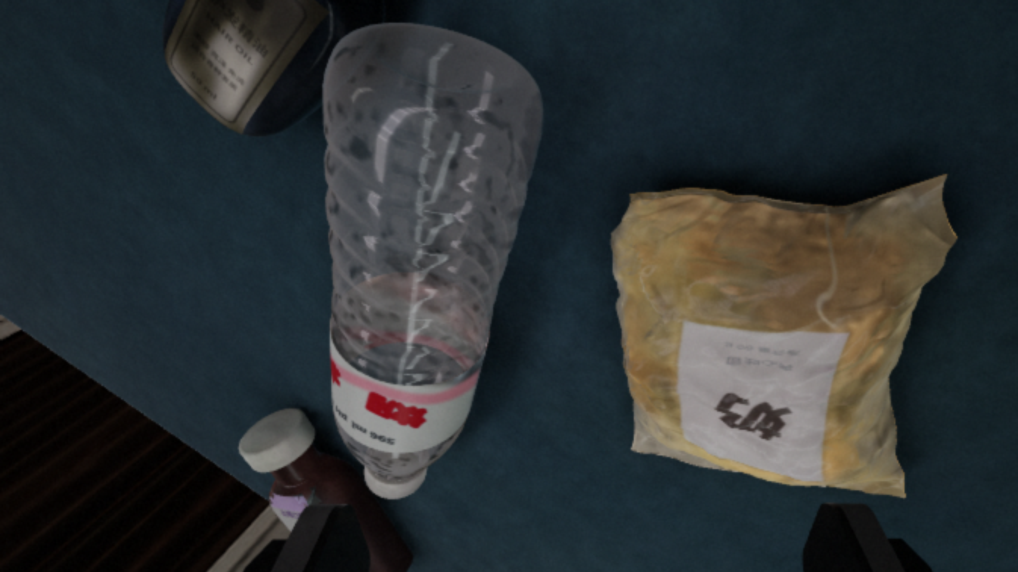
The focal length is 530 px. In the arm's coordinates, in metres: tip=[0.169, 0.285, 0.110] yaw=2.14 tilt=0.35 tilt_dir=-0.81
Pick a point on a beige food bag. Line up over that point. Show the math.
Beige food bag: pixel (734, 366)
Going straight down, the gripper lands at: (663, 305)
Error right in the picture ≈ 0.024 m
Error up in the picture ≈ -0.013 m
Picture right, in the arm's axes = (cos(yaw), sin(yaw)) = (cos(2.14), sin(2.14)) = (-0.539, 0.842)
Picture up, in the arm's axes = (-sin(yaw), cos(yaw)) = (-0.842, -0.539)
Move = error right * picture right + error up * picture up = 0.024 * (-0.539, 0.842) + (-0.013) * (-0.842, -0.539) = (-0.002, 0.027) m
New position = tip + move = (0.169, 0.285) + (-0.002, 0.027) = (0.167, 0.312) m
Distance to move = sqrt((-0.002)^2 + 0.027^2) = 0.027 m
Lined up before the move (within 0.02 m)? 0.027 >= 0.02, so no
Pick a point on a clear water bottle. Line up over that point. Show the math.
Clear water bottle: pixel (421, 168)
Going straight down, the gripper lands at: (663, 305)
Error right in the picture ≈ -0.062 m
Error up in the picture ≈ 0.043 m
Picture right, in the arm's axes = (cos(yaw), sin(yaw)) = (cos(2.14), sin(2.14)) = (-0.539, 0.842)
Picture up, in the arm's axes = (-sin(yaw), cos(yaw)) = (-0.842, -0.539)
Move = error right * picture right + error up * picture up = -0.062 * (-0.539, 0.842) + 0.043 * (-0.842, -0.539) = (-0.003, -0.075) m
New position = tip + move = (0.169, 0.285) + (-0.003, -0.075) = (0.166, 0.210) m
Distance to move = sqrt((-0.003)^2 + (-0.075)^2) = 0.075 m
Lined up before the move (within 0.02 m)? 0.075 >= 0.02, so no
